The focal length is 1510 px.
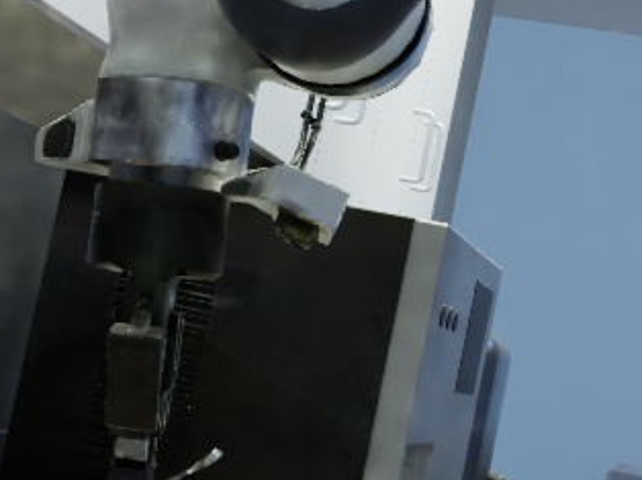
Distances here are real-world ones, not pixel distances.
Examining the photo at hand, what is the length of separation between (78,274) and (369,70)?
0.75m

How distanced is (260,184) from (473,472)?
1165 mm

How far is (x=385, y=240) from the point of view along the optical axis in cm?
139.6

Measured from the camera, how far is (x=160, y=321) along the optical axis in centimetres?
79.0

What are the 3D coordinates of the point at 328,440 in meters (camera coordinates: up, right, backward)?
(-0.183, 0.006, -1.387)

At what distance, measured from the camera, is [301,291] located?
1409mm

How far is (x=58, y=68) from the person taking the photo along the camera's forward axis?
1233 millimetres

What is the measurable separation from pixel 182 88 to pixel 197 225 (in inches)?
2.87

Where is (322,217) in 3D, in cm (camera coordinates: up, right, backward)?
(1.2, 0.0, -77.2)

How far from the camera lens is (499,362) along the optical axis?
6.339ft

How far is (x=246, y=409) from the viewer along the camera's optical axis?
1.41 metres

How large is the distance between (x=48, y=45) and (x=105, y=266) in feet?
1.21

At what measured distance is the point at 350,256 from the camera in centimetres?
140.2

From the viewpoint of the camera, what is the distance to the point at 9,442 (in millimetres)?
1459

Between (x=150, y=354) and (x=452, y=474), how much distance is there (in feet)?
3.21

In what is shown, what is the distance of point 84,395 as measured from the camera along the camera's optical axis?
1446 mm

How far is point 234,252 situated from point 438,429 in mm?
291

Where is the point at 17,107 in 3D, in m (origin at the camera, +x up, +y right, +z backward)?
(0.139, -0.318, -1.566)
